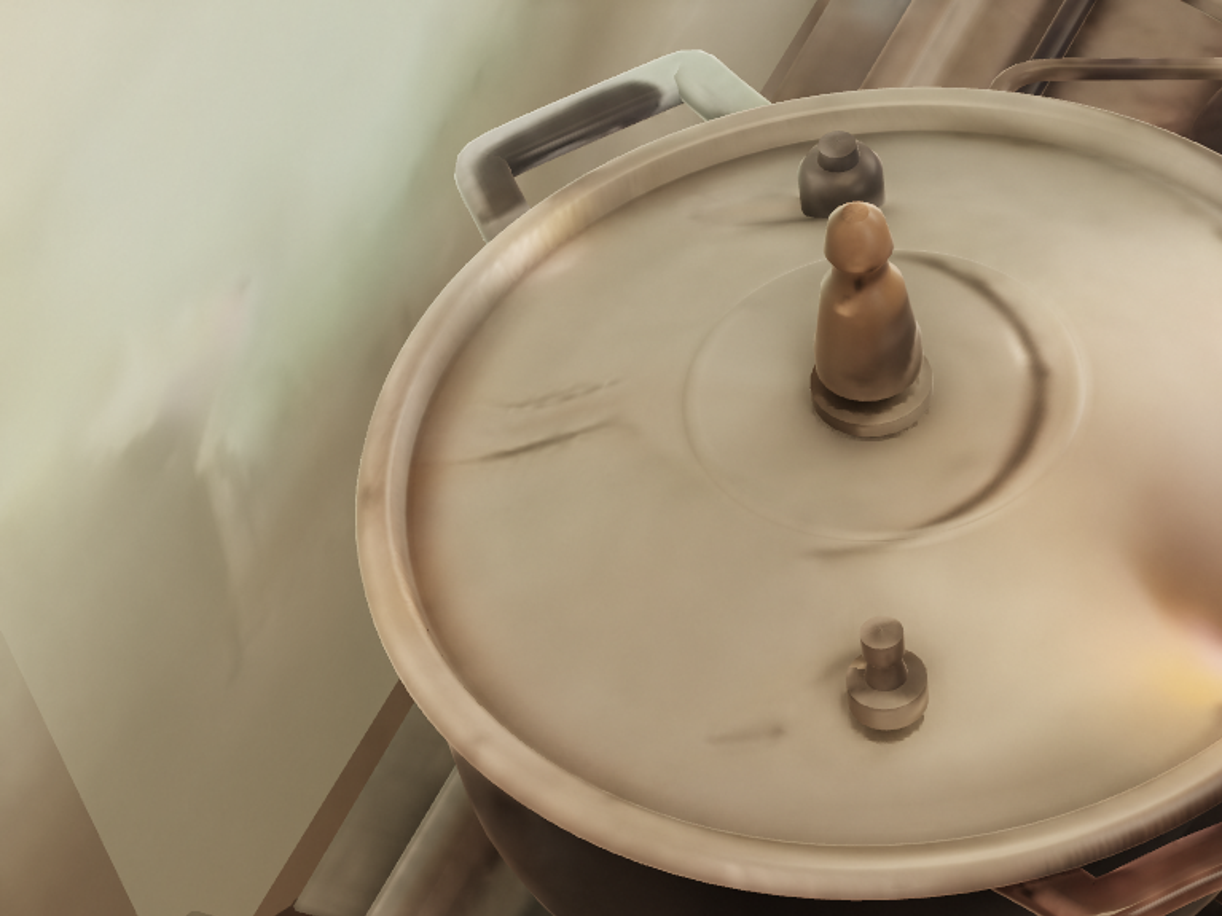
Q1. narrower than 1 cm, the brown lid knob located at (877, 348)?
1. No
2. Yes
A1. 1.

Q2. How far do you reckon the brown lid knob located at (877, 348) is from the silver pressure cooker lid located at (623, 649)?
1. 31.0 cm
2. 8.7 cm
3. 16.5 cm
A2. 2.

